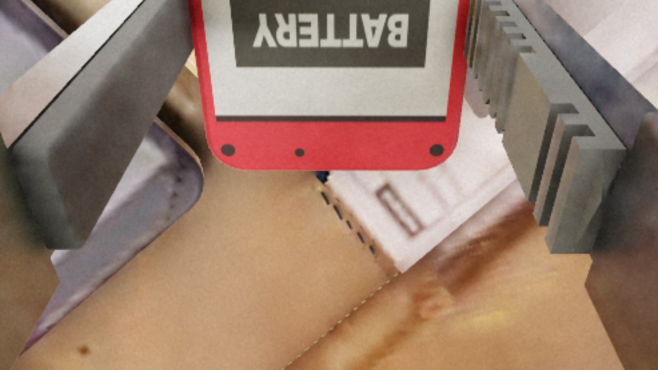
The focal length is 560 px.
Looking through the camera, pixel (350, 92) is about 9.5 cm away.
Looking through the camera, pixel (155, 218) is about 11.9 cm away.
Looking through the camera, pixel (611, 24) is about 13.5 cm away.
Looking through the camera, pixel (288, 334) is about 14.8 cm away.
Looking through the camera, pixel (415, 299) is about 14.2 cm away.
